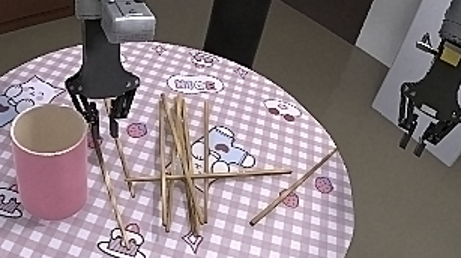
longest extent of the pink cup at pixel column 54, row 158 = 13.5 centimetres
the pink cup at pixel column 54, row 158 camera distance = 42.5 centimetres
